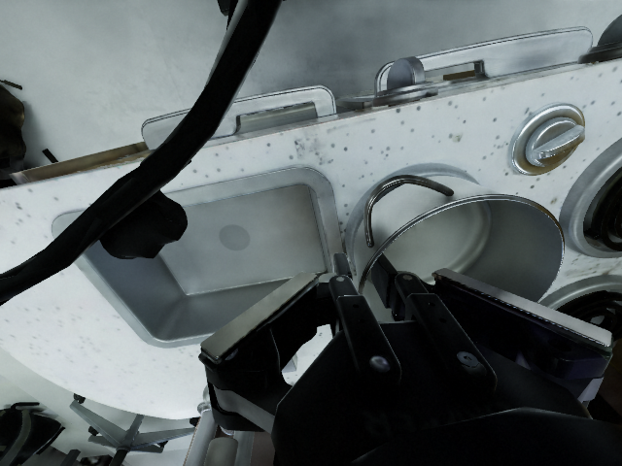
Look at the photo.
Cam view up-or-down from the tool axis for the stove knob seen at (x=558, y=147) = Up.
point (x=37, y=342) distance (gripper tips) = 393 mm.
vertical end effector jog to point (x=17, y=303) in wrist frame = 75 mm down.
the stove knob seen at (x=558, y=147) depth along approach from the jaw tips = 25 mm.
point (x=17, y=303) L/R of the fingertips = Left.
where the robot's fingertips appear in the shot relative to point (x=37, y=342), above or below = Above.
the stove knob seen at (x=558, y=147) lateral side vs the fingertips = Right.
